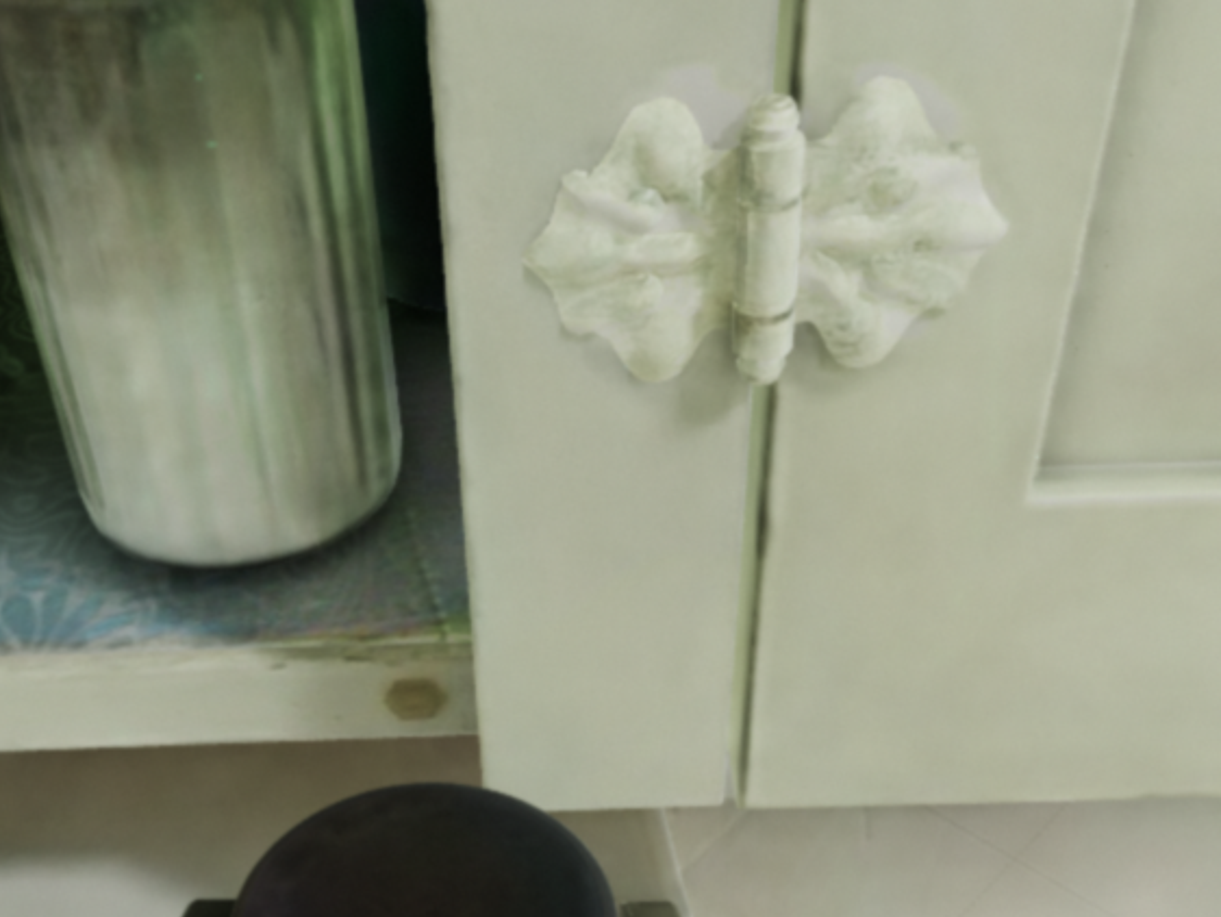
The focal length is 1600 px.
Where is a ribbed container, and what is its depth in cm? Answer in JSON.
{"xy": [161, 133], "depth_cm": 26.0}
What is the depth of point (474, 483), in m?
0.251
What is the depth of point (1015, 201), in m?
0.220
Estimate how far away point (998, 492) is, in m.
0.253
